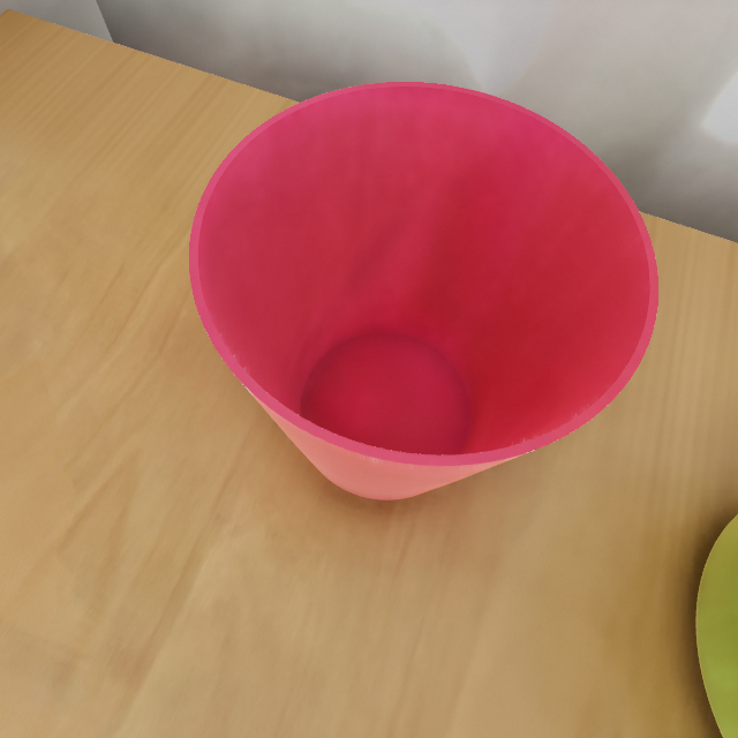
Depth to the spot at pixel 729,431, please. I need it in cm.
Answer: 16.4
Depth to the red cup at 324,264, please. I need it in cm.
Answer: 13.3
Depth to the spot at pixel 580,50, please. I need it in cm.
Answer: 20.5
